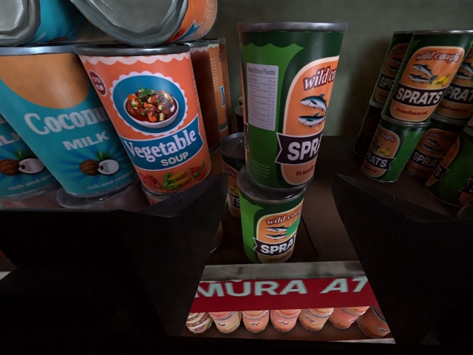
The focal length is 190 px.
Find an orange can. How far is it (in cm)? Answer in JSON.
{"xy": [144, 79], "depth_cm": 8.8}
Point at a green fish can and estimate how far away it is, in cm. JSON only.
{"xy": [280, 160], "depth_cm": 11.1}
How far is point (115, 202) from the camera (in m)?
0.13
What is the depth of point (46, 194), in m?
0.14
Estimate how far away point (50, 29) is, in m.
0.09
